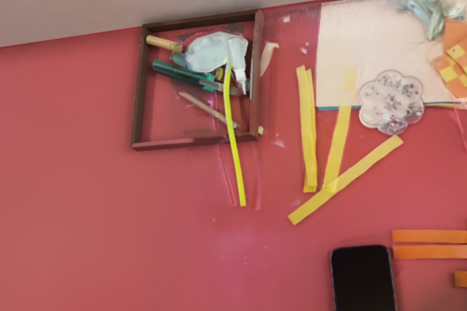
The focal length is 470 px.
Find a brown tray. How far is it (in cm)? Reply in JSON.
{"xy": [141, 99], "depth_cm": 87.3}
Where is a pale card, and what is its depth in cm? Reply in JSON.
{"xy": [363, 41], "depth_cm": 78.7}
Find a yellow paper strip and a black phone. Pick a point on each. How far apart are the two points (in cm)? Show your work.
Yellow paper strip: at (336, 141), depth ≈ 76.8 cm
Black phone: at (361, 307), depth ≈ 69.8 cm
Offset across the image ≈ 25.3 cm
Depth offset = 76.8 − 69.8 = 7.0 cm
Distance = √(offset across the image² + depth offset²) = √(25.3² + 7.0²) = 26.3 cm
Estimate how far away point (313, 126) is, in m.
0.782
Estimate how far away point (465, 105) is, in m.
0.724
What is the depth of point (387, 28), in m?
0.780
